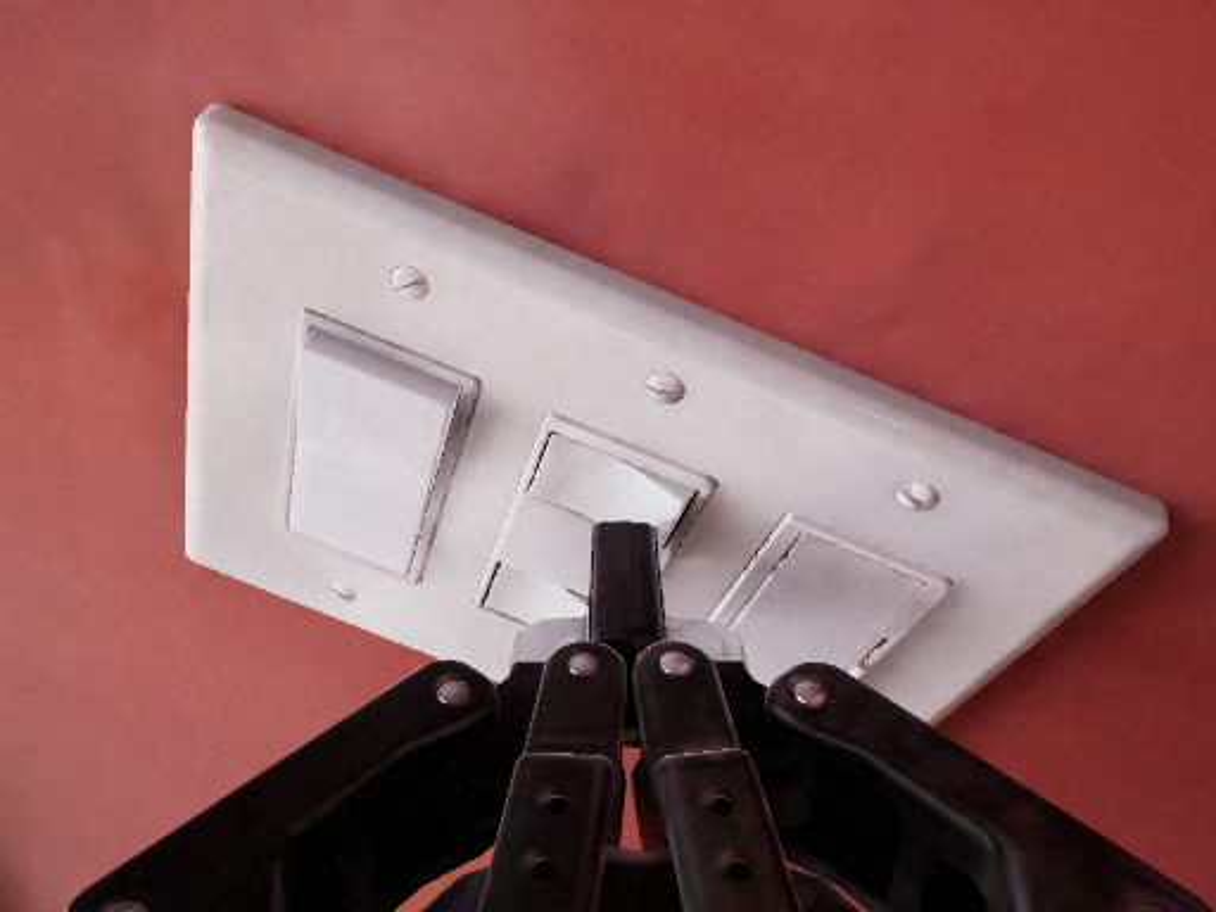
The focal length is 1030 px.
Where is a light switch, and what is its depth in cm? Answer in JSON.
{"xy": [378, 511], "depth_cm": 20.9}
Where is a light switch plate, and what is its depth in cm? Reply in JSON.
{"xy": [744, 447], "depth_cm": 17.6}
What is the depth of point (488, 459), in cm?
19.3
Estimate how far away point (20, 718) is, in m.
0.36
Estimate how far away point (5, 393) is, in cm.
23.0
